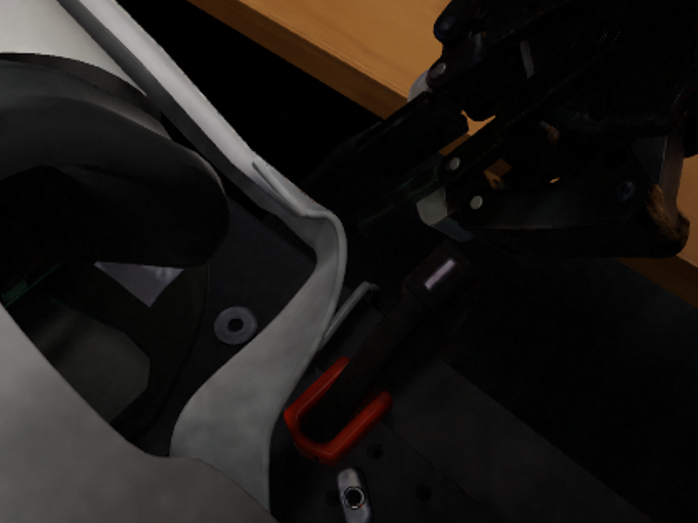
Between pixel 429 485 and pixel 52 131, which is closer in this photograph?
pixel 52 131

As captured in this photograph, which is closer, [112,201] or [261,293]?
[112,201]

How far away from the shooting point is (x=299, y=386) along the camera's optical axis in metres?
0.329

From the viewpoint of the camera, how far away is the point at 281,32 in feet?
1.508

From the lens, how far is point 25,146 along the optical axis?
0.556 ft

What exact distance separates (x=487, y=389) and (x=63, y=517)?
1144 millimetres

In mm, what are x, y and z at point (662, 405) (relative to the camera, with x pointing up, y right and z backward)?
(-236, 512, -1225)

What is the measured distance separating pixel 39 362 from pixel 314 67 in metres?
0.334

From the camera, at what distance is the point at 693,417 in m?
1.213

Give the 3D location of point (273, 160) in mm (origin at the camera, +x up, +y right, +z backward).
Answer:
(183, -136, -1365)

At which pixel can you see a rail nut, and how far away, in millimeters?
(363, 510), 296 millimeters

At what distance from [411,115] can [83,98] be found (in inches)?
4.61

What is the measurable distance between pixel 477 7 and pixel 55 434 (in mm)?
187

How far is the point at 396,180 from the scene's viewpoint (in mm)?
1495

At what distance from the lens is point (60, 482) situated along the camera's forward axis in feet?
0.503

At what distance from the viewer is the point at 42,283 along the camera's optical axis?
0.366 metres

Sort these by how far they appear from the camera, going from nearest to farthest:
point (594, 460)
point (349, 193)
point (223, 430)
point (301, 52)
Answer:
point (223, 430) → point (301, 52) → point (594, 460) → point (349, 193)

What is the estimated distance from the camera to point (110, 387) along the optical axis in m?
0.343

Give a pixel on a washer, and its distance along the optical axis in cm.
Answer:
(223, 337), 35.2 cm
